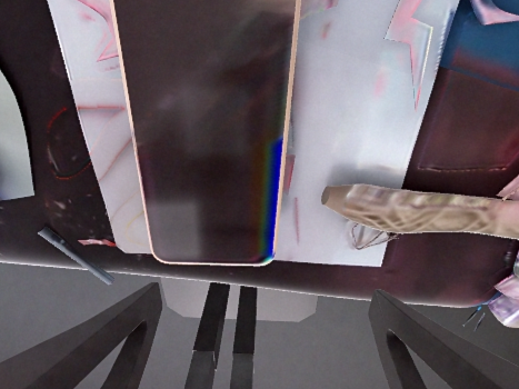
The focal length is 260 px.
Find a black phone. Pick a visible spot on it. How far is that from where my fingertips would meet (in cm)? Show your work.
Where the fingertips would meet: pixel (264, 298), depth: about 10.7 cm
Black phone: pixel (192, 111), depth: about 11.9 cm
Ahead = object depth - fingertip depth = 11.9 - 10.7 = 1.2 cm
Right of the fingertips: about -3.3 cm
Down from the fingertips: about -8.2 cm
Total distance = sqrt(ahead^2 + right^2 + down^2) = sqrt(1.2^2 + (-3.3)^2 + (-8.2)^2) = 8.9 cm
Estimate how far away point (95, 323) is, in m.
0.07
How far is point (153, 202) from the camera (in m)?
0.14
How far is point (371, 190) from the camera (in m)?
0.15
